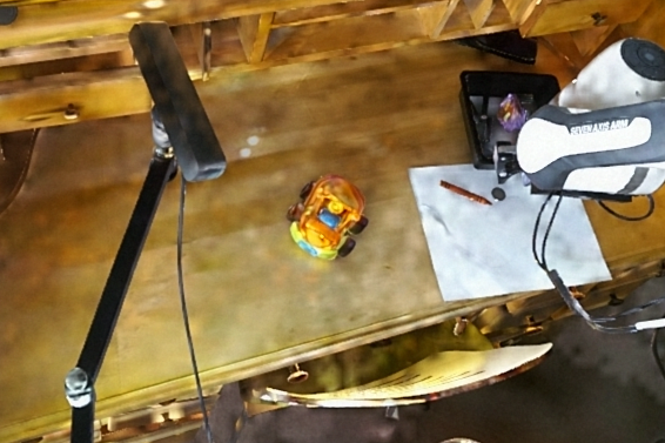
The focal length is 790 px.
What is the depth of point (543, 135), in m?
0.890
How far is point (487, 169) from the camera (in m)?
1.248
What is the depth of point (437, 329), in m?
1.440
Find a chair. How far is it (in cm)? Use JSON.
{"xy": [451, 376], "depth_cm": 116.1}
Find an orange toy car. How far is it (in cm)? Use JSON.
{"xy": [320, 209], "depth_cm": 112.0}
